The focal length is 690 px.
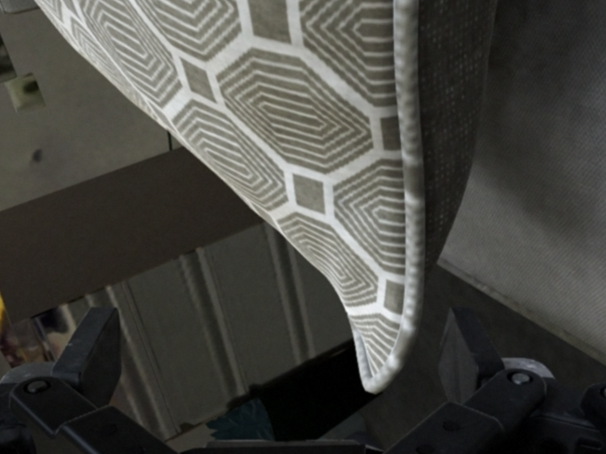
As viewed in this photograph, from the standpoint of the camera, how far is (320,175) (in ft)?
0.701

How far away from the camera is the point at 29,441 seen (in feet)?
0.465

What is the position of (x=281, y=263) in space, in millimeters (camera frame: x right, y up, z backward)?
(-42, -71, -1337)

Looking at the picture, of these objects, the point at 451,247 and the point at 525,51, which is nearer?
the point at 525,51

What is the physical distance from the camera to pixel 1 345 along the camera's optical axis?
1164 millimetres

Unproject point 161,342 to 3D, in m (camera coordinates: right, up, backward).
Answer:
(-0.261, -0.214, -1.285)

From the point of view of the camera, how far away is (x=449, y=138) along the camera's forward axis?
0.206 meters

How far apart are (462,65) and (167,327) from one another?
1133 mm

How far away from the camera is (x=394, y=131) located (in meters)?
0.192

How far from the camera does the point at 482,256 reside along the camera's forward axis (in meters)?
0.359

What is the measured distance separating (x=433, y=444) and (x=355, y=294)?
0.406ft

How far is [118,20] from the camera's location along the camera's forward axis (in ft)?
0.701

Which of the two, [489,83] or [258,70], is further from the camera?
[489,83]

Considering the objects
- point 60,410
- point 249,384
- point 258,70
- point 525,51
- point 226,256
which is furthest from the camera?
point 249,384

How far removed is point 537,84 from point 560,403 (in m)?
0.150

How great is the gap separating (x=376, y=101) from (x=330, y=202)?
0.044 m

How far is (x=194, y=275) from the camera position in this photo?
125.2 cm

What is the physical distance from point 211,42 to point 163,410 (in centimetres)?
124.4

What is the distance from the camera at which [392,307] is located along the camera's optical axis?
23.2 cm

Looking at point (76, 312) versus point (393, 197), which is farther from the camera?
point (76, 312)

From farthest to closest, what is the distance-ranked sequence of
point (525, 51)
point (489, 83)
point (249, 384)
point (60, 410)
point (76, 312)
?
point (249, 384), point (76, 312), point (489, 83), point (525, 51), point (60, 410)

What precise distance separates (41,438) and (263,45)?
0.107 m

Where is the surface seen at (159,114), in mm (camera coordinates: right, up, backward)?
(-50, 39, -241)
